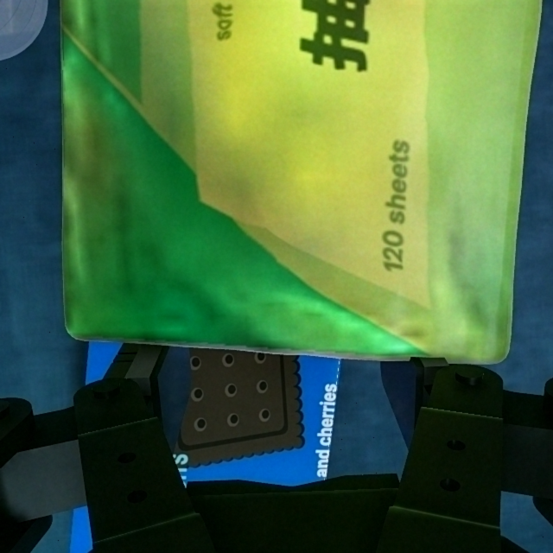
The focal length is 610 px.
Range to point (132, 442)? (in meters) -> 0.088 m.
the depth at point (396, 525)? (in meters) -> 0.066 m.
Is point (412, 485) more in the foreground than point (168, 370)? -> Yes.
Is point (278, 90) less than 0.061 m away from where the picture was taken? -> No.
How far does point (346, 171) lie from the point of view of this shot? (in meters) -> 0.120 m.
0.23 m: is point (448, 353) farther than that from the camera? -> No.
